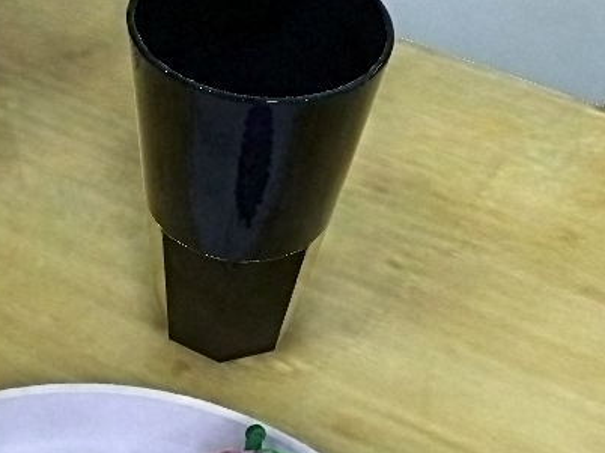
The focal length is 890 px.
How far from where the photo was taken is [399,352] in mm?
334

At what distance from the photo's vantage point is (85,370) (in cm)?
30.9

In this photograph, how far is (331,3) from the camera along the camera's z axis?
10.69 inches

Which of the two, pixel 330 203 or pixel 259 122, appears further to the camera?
pixel 330 203

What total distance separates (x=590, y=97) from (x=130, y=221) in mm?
289

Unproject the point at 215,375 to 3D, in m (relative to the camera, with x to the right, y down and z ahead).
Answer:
(-0.031, 0.053, 0.316)

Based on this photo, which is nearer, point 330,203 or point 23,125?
point 330,203

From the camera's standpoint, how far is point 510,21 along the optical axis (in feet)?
1.659

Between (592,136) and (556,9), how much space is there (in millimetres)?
93

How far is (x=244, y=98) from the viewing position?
0.219 meters

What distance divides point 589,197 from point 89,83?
23.3 centimetres

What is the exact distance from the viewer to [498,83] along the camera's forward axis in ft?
1.492

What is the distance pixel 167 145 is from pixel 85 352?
0.106 m

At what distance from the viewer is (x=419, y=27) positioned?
1.732 ft

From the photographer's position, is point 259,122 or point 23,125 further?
point 23,125

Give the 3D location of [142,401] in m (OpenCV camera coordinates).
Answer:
(-0.051, 0.056, 0.282)

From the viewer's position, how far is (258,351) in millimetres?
321

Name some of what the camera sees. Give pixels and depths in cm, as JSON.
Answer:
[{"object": "black cup", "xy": [286, 133], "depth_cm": 22.9}]
